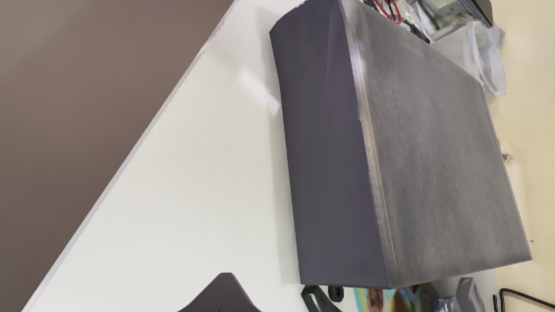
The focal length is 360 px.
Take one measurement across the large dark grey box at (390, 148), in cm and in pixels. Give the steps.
Real span ≈ 25.3 cm
Opposite edges: (360, 1), (419, 283)
Apparent span = √((419 − 360)² + (283 − 1)²) = 288 px
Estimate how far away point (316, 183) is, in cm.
31.4
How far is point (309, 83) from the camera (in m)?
0.340
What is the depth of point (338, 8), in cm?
32.8
